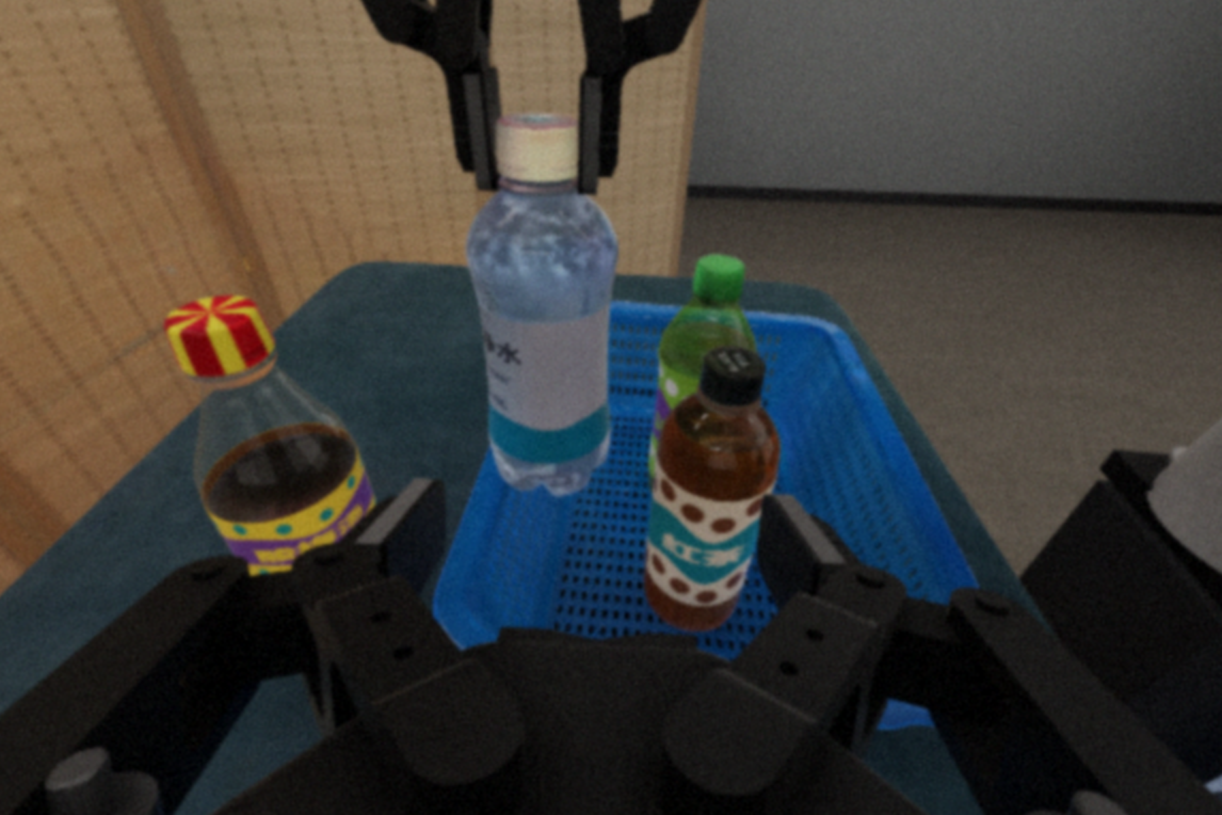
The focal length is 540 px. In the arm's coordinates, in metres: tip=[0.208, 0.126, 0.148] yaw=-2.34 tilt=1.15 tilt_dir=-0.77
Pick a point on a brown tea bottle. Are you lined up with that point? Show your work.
Brown tea bottle: at (696, 498)
Going straight down, the gripper lands at: (594, 791)
Error right in the picture: about 0.047 m
Error up in the picture: about 0.084 m
Picture right, in the arm's axes = (cos(yaw), sin(yaw)) = (cos(-2.34), sin(-2.34)) = (-0.696, -0.718)
Picture up, in the arm's axes = (-sin(yaw), cos(yaw)) = (0.718, -0.696)
Move = error right * picture right + error up * picture up = 0.047 * (-0.696, -0.718) + 0.084 * (0.718, -0.696) = (0.028, -0.092) m
Target = tip + move = (0.208, 0.126) + (0.028, -0.092) = (0.236, 0.034) m
Length of the move = sqrt(0.028^2 + (-0.092)^2) = 0.096 m
Lined up (within 0.02 m)? 0.096 >= 0.02, so no
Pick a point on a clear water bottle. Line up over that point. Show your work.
Clear water bottle: at (555, 365)
Going straight down, the gripper lands at: (594, 791)
Error right in the picture: about -0.021 m
Error up in the picture: about 0.077 m
Picture right, in the arm's axes = (cos(yaw), sin(yaw)) = (cos(-2.34), sin(-2.34)) = (-0.696, -0.718)
Picture up, in the arm's axes = (-sin(yaw), cos(yaw)) = (0.718, -0.696)
Move = error right * picture right + error up * picture up = -0.021 * (-0.696, -0.718) + 0.077 * (0.718, -0.696) = (0.070, -0.039) m
Target = tip + move = (0.208, 0.126) + (0.070, -0.039) = (0.278, 0.087) m
Length of the move = sqrt(0.070^2 + (-0.039)^2) = 0.080 m
Lined up before moving (within 0.02 m)? 0.080 >= 0.02, so no
